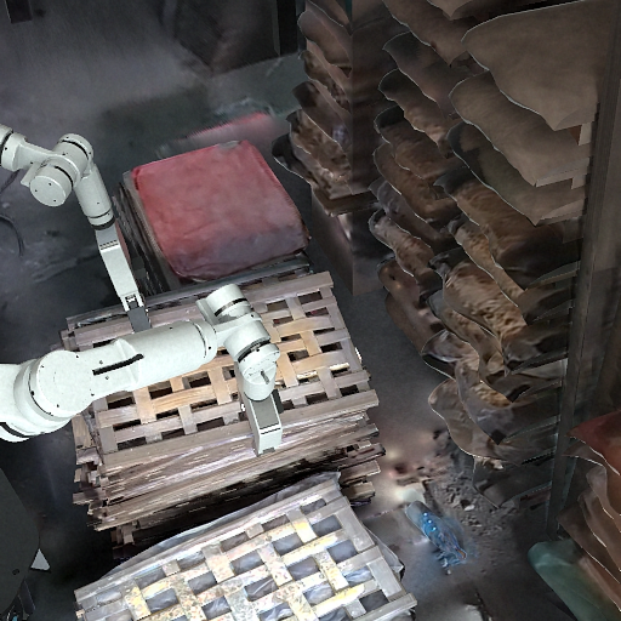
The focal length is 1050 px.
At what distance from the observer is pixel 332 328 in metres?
2.17

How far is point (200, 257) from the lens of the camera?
2504 millimetres

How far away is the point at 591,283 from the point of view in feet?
5.78

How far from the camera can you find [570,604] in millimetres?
1860

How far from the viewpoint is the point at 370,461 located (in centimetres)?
228.1

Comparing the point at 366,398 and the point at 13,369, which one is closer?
the point at 13,369

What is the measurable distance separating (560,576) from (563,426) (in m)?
0.29

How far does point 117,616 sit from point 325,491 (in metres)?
0.46

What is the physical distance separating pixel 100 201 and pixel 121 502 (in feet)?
1.97

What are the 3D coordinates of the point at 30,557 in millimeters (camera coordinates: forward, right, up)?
(1921, -514, -453)

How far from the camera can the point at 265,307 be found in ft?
7.12

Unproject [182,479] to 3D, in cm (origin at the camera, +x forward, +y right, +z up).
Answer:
(210.7, -25.8, -34.1)

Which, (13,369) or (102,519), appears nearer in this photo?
(13,369)

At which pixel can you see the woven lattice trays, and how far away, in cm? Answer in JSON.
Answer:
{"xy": [294, 392], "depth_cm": 203.0}

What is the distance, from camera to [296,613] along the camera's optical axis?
1.91 meters

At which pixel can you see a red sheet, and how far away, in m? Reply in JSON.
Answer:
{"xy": [229, 226], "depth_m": 2.594}

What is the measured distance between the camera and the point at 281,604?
1.93 m

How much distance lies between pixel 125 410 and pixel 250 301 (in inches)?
13.92

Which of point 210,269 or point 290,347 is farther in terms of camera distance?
point 210,269

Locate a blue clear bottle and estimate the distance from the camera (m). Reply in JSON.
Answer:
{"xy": [448, 537], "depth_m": 2.194}
